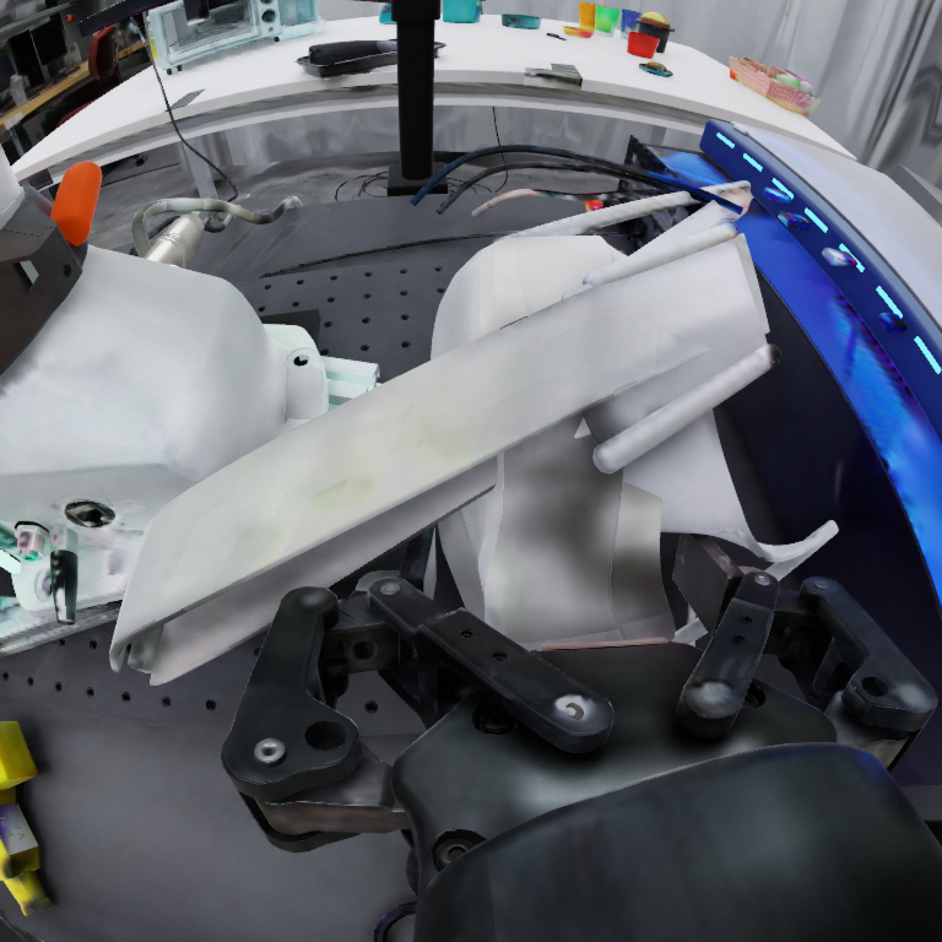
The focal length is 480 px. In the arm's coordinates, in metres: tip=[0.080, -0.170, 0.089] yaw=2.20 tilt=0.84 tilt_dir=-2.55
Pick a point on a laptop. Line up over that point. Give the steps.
Laptop: at (850, 214)
Where the gripper would land: (534, 576)
Offset right in the picture ≈ 0.229 m
Offset up in the picture ≈ 0.209 m
Picture right, in the arm's axes = (cos(yaw), sin(yaw)) = (cos(2.20), sin(2.20)) = (-0.589, 0.808)
Picture up, in the arm's axes = (-sin(yaw), cos(yaw)) = (-0.808, -0.589)
Move = offset right × picture right + offset up × picture up = 0.229 × (-0.589, 0.808) + 0.209 × (-0.808, -0.589) = (-0.304, 0.062) m
New position = tip + move = (0.080, -0.170) + (-0.304, 0.062) = (-0.224, -0.108) m
Length of the move = √((-0.304)² + 0.062²) = 0.310 m
Lined up before moving (within 0.02 m)? 0.310 ≥ 0.02, so no
